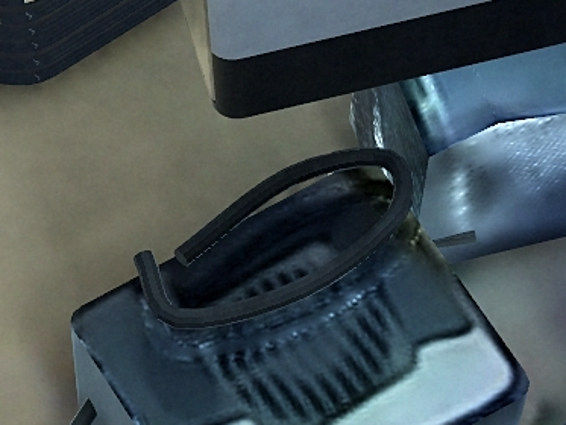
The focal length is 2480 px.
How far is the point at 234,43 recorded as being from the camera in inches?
17.37

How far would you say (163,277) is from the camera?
0.575 m

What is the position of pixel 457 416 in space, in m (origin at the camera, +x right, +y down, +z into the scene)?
(0.039, 0.046, 0.556)

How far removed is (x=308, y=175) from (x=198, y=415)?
65 millimetres

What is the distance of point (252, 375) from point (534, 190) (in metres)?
0.095

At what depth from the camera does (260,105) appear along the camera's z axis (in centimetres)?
45.8

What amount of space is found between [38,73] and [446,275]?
140 mm

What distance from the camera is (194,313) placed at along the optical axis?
558mm

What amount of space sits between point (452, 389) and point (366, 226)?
0.155 feet

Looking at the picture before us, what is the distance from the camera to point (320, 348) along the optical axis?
565 millimetres

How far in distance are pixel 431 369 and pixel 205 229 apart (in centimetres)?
6.1

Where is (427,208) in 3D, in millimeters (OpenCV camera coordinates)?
(35, -1, 604)

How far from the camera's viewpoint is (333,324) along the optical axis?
569 mm

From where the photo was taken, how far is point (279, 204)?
58.6 centimetres

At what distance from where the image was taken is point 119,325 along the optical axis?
0.567m

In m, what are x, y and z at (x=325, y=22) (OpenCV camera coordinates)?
(0.008, -0.034, 0.443)

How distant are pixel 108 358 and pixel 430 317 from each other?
0.244 ft

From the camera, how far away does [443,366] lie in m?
0.563
